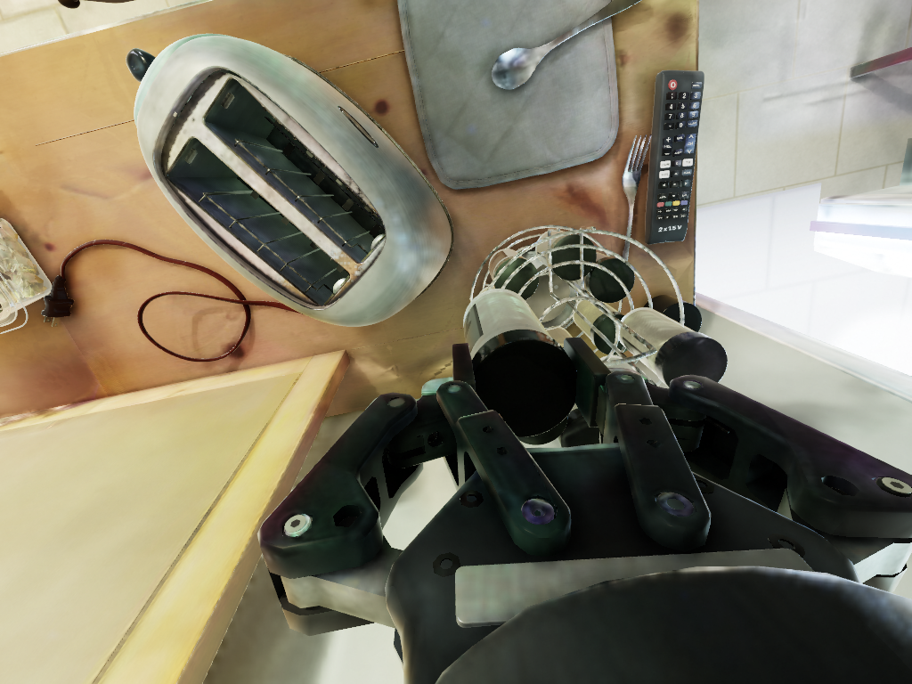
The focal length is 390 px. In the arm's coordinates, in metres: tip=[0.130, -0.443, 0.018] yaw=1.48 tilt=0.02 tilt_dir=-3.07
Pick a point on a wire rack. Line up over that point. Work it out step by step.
Wire rack: pixel (565, 299)
Going straight down, the gripper lands at: (498, 314)
Offset right in the picture ≈ 0.065 m
Offset up in the picture ≈ -0.018 m (as if seen from straight overhead; perspective puts the point's pixel above the landing spot)
Picture right, in the arm's axes = (cos(yaw), sin(yaw)) = (cos(1.48), sin(1.48)) = (0.091, 0.996)
Picture up, in the arm's axes = (-sin(yaw), cos(yaw)) = (-0.996, 0.091)
Move = offset right × picture right + offset up × picture up = 0.065 × (0.091, 0.996) + (-0.018) × (-0.996, 0.091) = (0.024, 0.063) m
New position = tip + move = (0.130, -0.443) + (0.024, 0.063) = (0.154, -0.380) m
Distance to move = √(0.024² + 0.063²) = 0.067 m
Already lined up (within 0.02 m)? 0.067 ≥ 0.02, so no
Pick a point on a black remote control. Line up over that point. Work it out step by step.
Black remote control: pixel (683, 126)
Going straight down, the gripper lands at: (498, 314)
Offset right in the picture ≈ 0.226 m
Offset up in the picture ≈ 0.120 m
Picture right, in the arm's axes = (cos(yaw), sin(yaw)) = (cos(1.48), sin(1.48)) = (0.091, 0.996)
Picture up, in the arm's axes = (-sin(yaw), cos(yaw)) = (-0.996, 0.091)
Move = offset right × picture right + offset up × picture up = 0.226 × (0.091, 0.996) + 0.120 × (-0.996, 0.091) = (-0.099, 0.236) m
New position = tip + move = (0.130, -0.443) + (-0.099, 0.236) = (0.031, -0.207) m
Distance to move = √((-0.099)² + 0.236²) = 0.256 m
Already lined up (within 0.02 m)? 0.256 ≥ 0.02, so no
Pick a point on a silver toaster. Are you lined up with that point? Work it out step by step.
Silver toaster: pixel (236, 120)
Going straight down, the gripper lands at: (498, 314)
Offset right in the picture ≈ -0.196 m
Offset up in the picture ≈ 0.134 m
Picture right, in the arm's axes = (cos(yaw), sin(yaw)) = (cos(1.48), sin(1.48)) = (0.091, 0.996)
Picture up, in the arm's axes = (-sin(yaw), cos(yaw)) = (-0.996, 0.091)
Move = offset right × picture right + offset up × picture up = -0.196 × (0.091, 0.996) + 0.134 × (-0.996, 0.091) = (-0.151, -0.183) m
New position = tip + move = (0.130, -0.443) + (-0.151, -0.183) = (-0.021, -0.626) m
Distance to move = √((-0.151)² + (-0.183)²) = 0.237 m
Lined up (within 0.02 m)? 0.237 ≥ 0.02, so no
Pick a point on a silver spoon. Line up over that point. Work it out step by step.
Silver spoon: pixel (520, 60)
Going straight down, the gripper lands at: (498, 314)
Offset right in the picture ≈ 0.055 m
Offset up in the picture ≈ 0.191 m
Picture right, in the arm's axes = (cos(yaw), sin(yaw)) = (cos(1.48), sin(1.48)) = (0.091, 0.996)
Picture up, in the arm's axes = (-sin(yaw), cos(yaw)) = (-0.996, 0.091)
Move = offset right × picture right + offset up × picture up = 0.055 × (0.091, 0.996) + 0.191 × (-0.996, 0.091) = (-0.185, 0.072) m
New position = tip + move = (0.130, -0.443) + (-0.185, 0.072) = (-0.055, -0.371) m
Distance to move = √((-0.185)² + 0.072²) = 0.199 m
Already lined up (within 0.02 m)? 0.199 ≥ 0.02, so no
